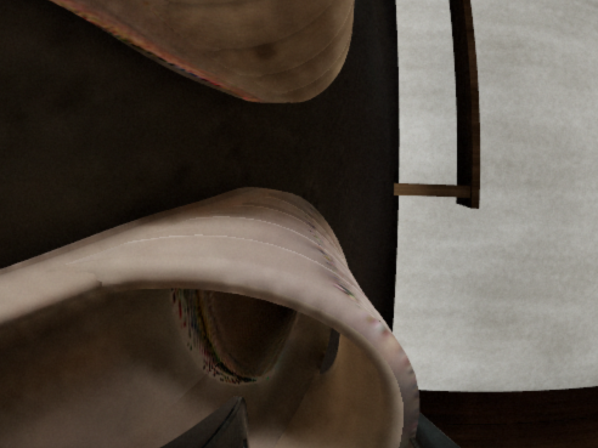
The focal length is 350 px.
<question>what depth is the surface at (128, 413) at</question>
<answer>74 millimeters</answer>
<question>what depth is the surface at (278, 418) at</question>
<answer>149 millimeters</answer>
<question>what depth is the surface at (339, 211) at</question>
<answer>399 millimeters</answer>
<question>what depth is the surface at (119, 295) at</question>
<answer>75 millimeters</answer>
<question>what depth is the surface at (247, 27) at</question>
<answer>82 millimeters</answer>
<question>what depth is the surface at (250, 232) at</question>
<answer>84 millimeters</answer>
